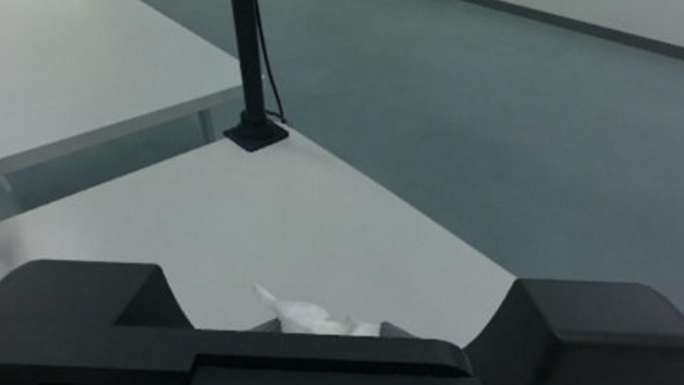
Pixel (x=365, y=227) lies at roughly 16.4 in from the camera.
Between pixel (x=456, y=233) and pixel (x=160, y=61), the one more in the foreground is pixel (x=160, y=61).
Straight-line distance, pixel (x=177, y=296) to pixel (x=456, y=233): 49.9 in.
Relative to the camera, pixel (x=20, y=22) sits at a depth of 33.9 in.
